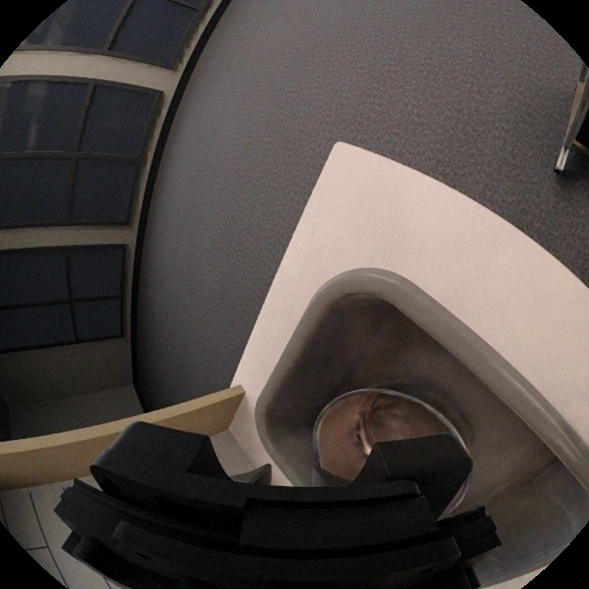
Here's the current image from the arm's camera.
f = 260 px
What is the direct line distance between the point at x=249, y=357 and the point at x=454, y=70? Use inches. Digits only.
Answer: 38.9
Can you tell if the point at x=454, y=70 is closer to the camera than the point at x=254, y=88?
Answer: yes
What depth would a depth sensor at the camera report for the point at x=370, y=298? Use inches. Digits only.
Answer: 5.7
